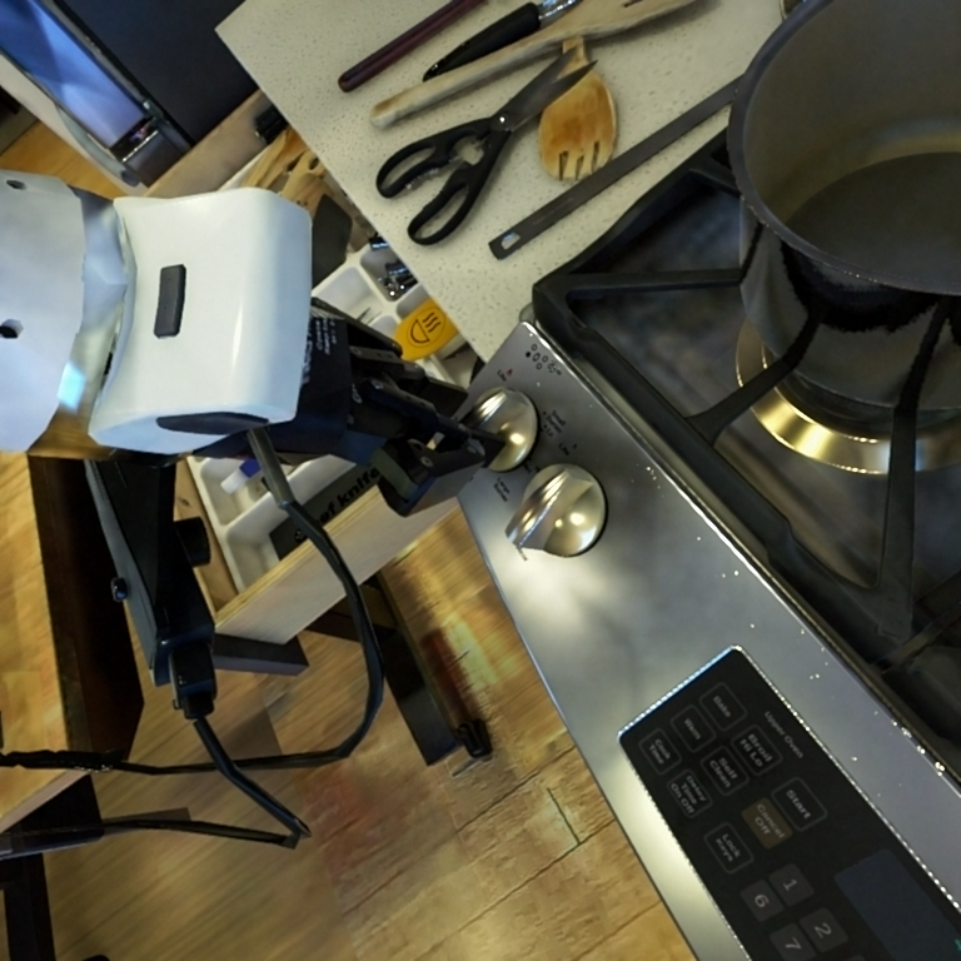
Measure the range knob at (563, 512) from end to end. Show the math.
Real size ≈ 5.3 cm
Edge pixels: (544, 551), (586, 469)
Size in pixels = sqrt((586 - 544)^2 + (551 - 469)^2) = 92 px
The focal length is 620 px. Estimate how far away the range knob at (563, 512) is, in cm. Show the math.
Distance from the camera = focal length * real size / size in pixels = 620 * 5.3 / 92 = 35.7 cm
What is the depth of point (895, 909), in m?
0.248
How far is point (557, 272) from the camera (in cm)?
38.4
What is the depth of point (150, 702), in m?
1.582
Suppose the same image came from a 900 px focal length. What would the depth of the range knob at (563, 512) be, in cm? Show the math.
Distance from the camera = focal length * real size / size in pixels = 900 * 5.3 / 92 = 51.8 cm
